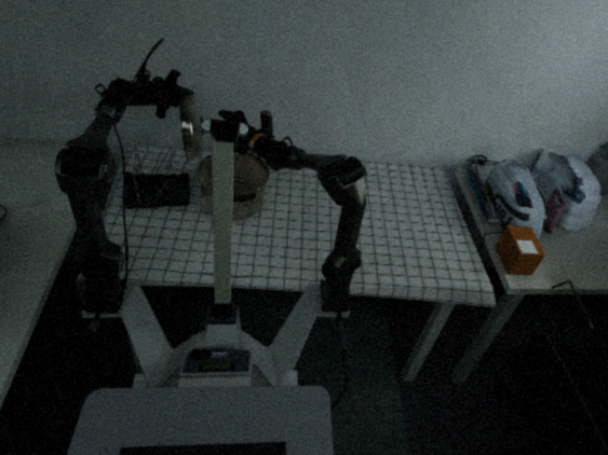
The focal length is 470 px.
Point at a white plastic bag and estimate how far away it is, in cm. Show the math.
Location: (516, 196)
Edge pixels: (497, 205), (539, 195)
Apparent span = sqrt((539 - 497)^2 + (205 - 195)^2) = 43 px
Real span ≈ 15.4 cm
Distance from the camera = focal length * real span / apparent span = 470 * 15.4 / 43 = 168.3 cm
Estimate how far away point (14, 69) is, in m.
1.45
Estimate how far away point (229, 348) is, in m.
1.20
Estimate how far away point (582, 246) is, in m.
1.70
